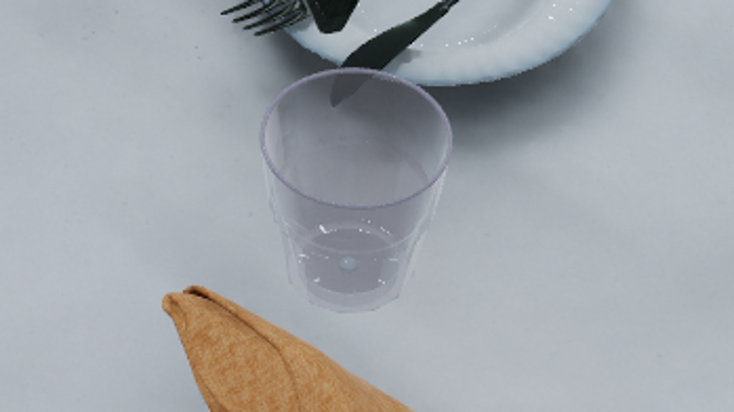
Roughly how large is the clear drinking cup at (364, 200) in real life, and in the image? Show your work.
Actual size ≈ 10.9 cm
Edge pixels: (345, 67), (380, 306)
Size in the image = √((380 - 345)² + (306 - 67)²) = 242 px
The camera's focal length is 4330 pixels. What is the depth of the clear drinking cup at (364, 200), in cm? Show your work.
Depth = focal length × actual size / size in the image = 4330 × 10.9 / 242 = 195.0 cm
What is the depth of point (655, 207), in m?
2.012
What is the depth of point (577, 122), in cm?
204.9
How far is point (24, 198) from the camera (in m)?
1.994
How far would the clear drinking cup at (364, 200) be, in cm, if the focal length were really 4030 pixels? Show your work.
Depth = focal length × actual size / size in the image = 4030 × 10.9 / 242 = 181.5 cm
